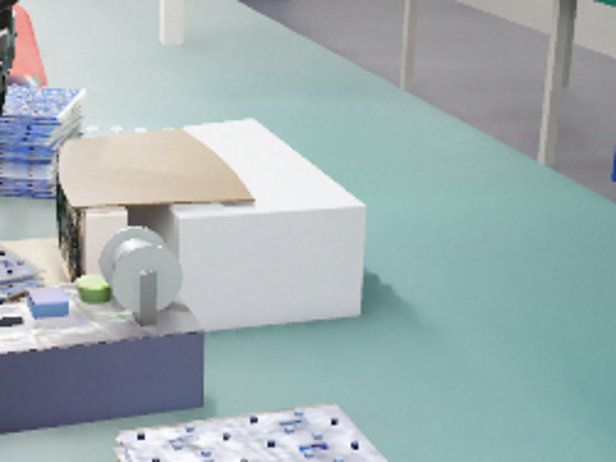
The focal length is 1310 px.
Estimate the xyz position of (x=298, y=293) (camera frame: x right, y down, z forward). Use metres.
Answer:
(-0.010, 0.064, 1.354)

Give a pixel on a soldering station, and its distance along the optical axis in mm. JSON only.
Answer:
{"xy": [96, 337], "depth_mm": 1119}

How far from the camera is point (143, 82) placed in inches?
96.22

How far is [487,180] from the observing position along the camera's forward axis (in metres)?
1.912

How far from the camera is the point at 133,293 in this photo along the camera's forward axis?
3.731ft

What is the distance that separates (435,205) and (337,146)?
1.061 feet

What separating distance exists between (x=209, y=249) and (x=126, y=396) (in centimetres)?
21.7

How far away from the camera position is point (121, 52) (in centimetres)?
270.3

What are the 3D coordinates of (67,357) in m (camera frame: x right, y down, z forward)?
(-0.199, 0.105, 1.107)

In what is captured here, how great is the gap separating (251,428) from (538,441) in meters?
0.297

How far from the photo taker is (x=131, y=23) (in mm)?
3044

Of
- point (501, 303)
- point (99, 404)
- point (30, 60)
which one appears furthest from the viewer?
point (30, 60)

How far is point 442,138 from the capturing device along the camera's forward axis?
2140 mm

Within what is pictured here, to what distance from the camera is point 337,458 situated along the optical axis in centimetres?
91.0

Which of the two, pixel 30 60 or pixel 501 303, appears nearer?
pixel 501 303

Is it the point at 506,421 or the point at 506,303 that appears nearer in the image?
the point at 506,421

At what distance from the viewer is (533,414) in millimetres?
1177

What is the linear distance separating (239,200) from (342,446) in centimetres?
43.5
